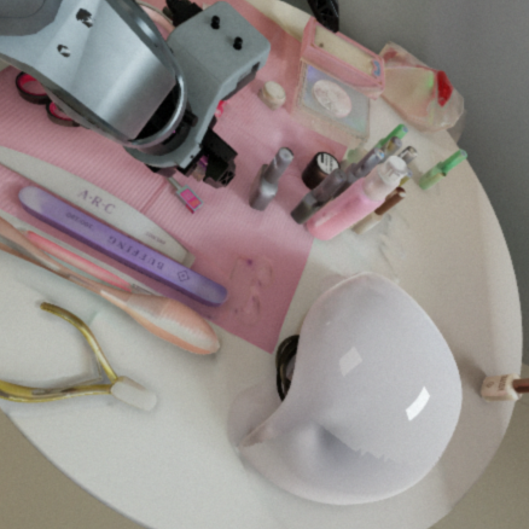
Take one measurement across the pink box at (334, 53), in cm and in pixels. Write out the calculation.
True span ≈ 12.9 cm
Endpoints: (303, 36), (385, 81)
Apparent span = √((385 - 303)² + (81 - 36)²) = 94 px
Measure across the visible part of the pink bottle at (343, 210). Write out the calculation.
True span ≈ 3.1 cm
Endpoints: (334, 199), (353, 223)
Apparent span = √((353 - 334)² + (223 - 199)²) = 31 px
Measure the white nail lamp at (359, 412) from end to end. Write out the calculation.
True span ≈ 16.6 cm
Endpoints: (312, 499), (418, 304)
Apparent span = √((418 - 312)² + (499 - 304)²) = 222 px
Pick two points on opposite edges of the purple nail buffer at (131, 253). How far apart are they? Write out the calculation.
True span ≈ 18.2 cm
Endpoints: (18, 193), (224, 302)
Apparent span = √((224 - 18)² + (302 - 193)²) = 233 px
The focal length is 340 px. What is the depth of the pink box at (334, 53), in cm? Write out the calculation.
Depth = focal length · true span / apparent span = 340 · 12.9 / 94 = 46.7 cm
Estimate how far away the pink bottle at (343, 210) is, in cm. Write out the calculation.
Depth = focal length · true span / apparent span = 340 · 3.1 / 31 = 34.0 cm
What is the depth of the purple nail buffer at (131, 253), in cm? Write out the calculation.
Depth = focal length · true span / apparent span = 340 · 18.2 / 233 = 26.6 cm
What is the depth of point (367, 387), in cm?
21.8
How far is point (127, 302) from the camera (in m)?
0.258
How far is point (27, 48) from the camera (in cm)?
12.5
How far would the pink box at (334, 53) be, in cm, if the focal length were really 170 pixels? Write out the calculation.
Depth = focal length · true span / apparent span = 170 · 12.9 / 94 = 23.3 cm
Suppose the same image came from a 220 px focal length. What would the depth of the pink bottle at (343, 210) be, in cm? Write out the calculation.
Depth = focal length · true span / apparent span = 220 · 3.1 / 31 = 22.0 cm
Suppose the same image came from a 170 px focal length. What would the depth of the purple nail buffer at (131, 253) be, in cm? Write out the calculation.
Depth = focal length · true span / apparent span = 170 · 18.2 / 233 = 13.3 cm
